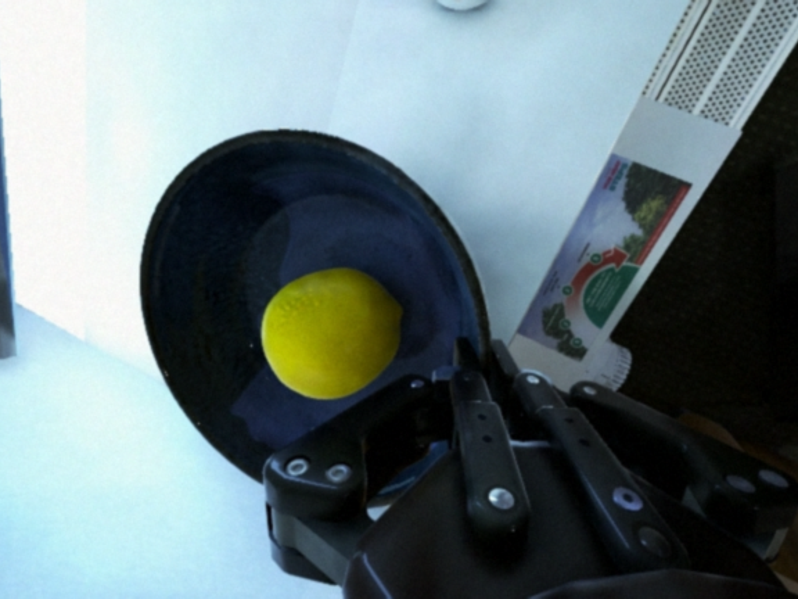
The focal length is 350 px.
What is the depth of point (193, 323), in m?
0.202
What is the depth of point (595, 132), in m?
0.187
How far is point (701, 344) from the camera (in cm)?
91.4
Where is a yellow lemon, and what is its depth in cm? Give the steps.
Position in the image: (308, 339)
Edge pixels: (280, 381), (378, 282)
Size in the image = √((378 − 280)² + (381 − 282)²) = 139 px
True size ≈ 6.7 cm
Depth = focal length × true size ÷ size in the image = 350 × 6.7 ÷ 139 = 16.9 cm
